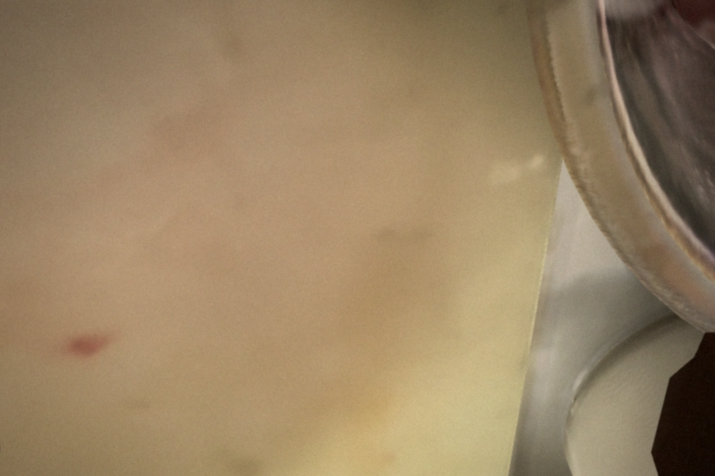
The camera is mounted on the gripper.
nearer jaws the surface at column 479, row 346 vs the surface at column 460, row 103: the surface at column 460, row 103
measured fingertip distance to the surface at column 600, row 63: 70 millimetres
